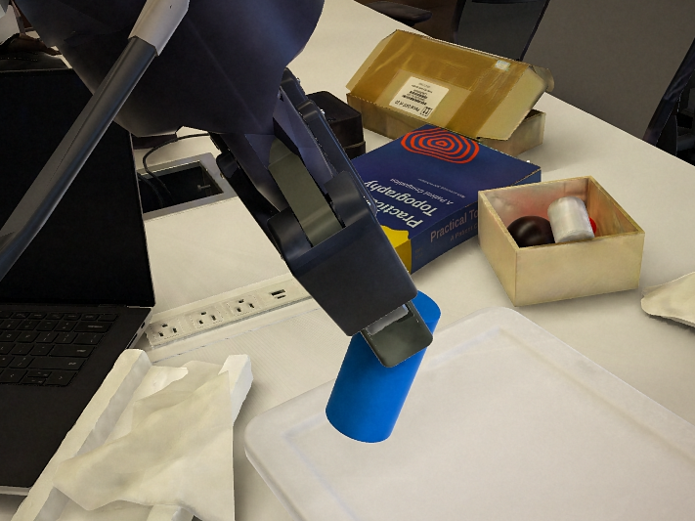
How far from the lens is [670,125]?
1427mm

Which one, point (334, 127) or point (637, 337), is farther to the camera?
point (334, 127)

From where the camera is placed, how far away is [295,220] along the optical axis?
0.219 metres

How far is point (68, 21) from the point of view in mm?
206

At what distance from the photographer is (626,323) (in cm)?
71.9

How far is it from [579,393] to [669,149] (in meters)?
1.113

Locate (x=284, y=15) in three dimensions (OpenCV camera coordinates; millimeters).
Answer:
(-17, -65, 217)

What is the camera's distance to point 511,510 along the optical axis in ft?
1.306

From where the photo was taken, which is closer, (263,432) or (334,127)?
(263,432)

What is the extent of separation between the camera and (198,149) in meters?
1.147

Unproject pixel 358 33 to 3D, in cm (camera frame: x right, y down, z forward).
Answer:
(2.1, -44.3, 158.9)

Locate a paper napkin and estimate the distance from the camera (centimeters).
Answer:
(194,412), 59.9 centimeters

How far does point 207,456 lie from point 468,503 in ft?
0.758

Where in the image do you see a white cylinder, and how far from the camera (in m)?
(560, 211), 0.744 m

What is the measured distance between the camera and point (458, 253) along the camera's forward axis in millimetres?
844

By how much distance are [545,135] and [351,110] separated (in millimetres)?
268

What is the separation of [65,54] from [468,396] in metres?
0.317

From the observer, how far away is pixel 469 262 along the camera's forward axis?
2.715 feet

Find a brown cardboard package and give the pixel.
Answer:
(461, 78)

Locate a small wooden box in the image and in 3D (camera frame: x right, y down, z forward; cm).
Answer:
(519,272), at (15.5, 1.1, 73.3)
